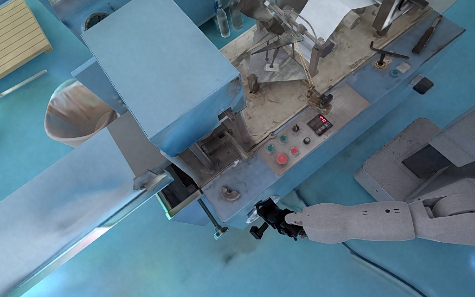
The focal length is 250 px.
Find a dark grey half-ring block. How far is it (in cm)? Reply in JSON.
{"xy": [223, 192], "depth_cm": 95.6}
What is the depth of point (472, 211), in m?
0.586
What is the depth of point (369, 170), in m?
1.420
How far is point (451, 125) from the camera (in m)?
0.960
